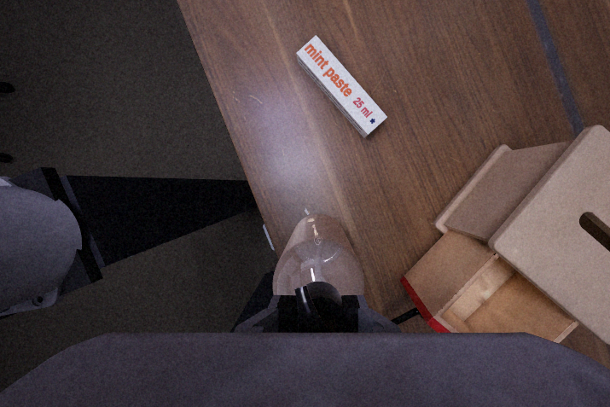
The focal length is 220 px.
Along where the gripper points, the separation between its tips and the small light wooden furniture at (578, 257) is 5.6 centimetres.
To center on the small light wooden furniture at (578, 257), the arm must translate right.
